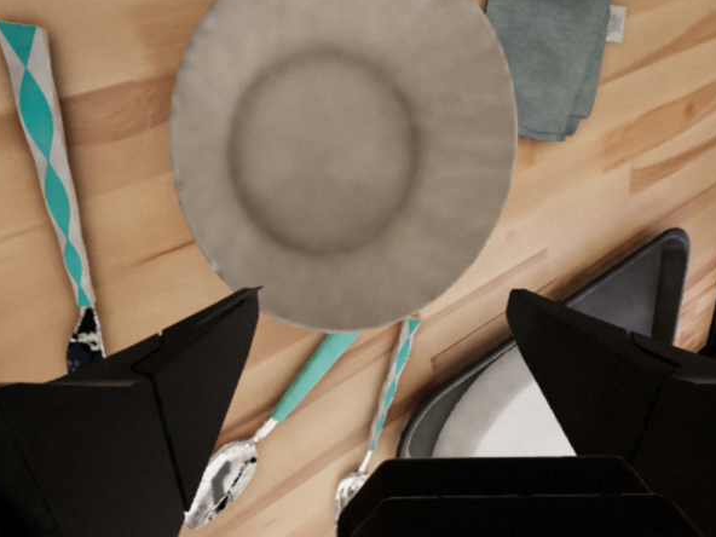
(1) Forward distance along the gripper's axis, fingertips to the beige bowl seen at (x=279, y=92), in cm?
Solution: 10.0 centimeters
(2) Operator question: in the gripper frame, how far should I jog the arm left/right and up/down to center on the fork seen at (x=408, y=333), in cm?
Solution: 3.7 centimeters right / 10.4 centimeters down
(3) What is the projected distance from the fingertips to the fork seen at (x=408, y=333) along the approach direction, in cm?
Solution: 12.8 centimeters
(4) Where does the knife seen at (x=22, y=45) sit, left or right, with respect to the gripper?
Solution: left
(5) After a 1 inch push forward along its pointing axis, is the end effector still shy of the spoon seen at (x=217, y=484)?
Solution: yes
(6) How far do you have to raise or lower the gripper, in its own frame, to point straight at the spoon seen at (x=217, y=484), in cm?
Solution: 18.2 centimeters down
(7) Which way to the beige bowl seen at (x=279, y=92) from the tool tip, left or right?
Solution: left
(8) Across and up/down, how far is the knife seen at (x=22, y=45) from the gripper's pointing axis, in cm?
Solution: 14.0 centimeters left / 8.5 centimeters up
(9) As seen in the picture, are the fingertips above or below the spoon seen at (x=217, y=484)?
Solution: above
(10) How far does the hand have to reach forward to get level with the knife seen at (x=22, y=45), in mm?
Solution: 57 millimeters
